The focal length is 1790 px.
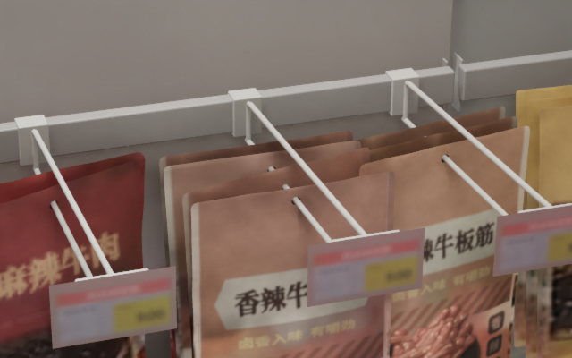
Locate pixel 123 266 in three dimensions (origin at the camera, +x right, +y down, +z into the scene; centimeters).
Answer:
(-12.9, 6.9, 142.5)

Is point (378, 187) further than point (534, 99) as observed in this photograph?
No

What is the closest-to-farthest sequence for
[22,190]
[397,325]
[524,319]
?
[22,190] → [397,325] → [524,319]

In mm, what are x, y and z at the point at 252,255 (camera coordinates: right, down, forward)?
(-26, 58, 1369)

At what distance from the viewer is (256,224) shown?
4.457 feet

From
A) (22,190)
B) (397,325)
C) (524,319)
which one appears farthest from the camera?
(524,319)

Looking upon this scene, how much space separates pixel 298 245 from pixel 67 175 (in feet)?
0.607

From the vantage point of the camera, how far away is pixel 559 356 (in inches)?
63.53

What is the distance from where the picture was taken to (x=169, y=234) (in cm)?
142.2

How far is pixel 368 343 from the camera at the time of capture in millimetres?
1441

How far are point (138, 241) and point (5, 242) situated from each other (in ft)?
0.410

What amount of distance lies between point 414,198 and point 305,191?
0.115m

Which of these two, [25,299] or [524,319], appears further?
[524,319]

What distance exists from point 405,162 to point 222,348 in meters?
0.205

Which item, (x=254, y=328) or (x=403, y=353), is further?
(x=403, y=353)

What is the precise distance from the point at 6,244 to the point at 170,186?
0.139m

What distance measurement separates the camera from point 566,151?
1.515 m

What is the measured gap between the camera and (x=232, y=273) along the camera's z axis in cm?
137.0

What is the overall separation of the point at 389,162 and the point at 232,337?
18.3 cm

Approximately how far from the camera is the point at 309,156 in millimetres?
1419

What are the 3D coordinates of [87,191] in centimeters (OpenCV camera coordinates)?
(-15.2, 1.0, 137.6)

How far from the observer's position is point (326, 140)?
4.724 feet

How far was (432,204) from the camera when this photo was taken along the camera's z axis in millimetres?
1444
